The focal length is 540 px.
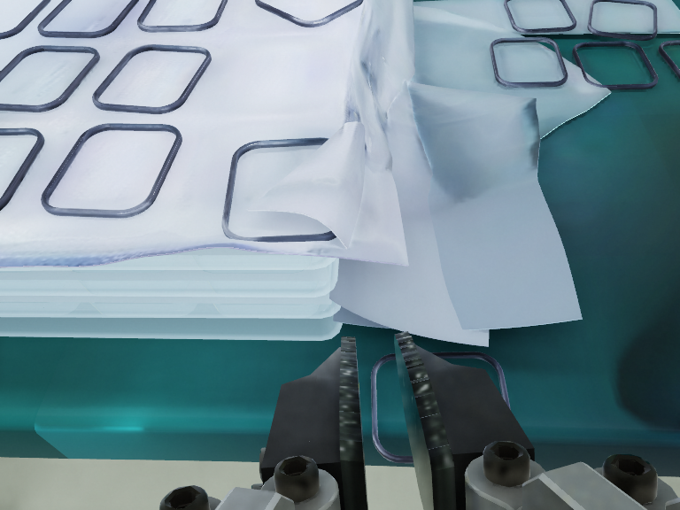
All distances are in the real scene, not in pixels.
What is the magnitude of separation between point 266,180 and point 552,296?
0.096 metres

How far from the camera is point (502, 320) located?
172mm

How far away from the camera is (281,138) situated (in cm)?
18.2

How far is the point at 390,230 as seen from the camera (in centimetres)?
16.1

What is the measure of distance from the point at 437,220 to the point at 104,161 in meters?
0.119

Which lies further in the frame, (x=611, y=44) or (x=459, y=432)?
(x=611, y=44)

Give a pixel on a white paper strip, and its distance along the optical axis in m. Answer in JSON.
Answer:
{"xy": [484, 8], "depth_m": 0.333}

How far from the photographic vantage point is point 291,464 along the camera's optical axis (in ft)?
0.221

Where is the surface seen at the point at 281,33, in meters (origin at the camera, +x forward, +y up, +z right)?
(0.228, 0.093, -0.025)

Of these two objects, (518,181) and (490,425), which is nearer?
(490,425)

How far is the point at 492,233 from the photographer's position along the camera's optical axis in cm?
19.2

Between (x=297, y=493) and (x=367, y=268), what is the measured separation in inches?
4.93

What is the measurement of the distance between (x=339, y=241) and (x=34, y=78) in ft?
0.505

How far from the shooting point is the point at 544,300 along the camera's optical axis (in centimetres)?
17.0

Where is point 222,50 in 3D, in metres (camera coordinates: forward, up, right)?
(0.221, 0.083, -0.048)

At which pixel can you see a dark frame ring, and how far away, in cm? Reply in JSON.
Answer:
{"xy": [374, 421], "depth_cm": 16.9}

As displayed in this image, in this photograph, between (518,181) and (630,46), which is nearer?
(518,181)

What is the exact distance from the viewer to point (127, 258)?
5.71 inches

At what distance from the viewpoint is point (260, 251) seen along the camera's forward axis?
5.48 inches
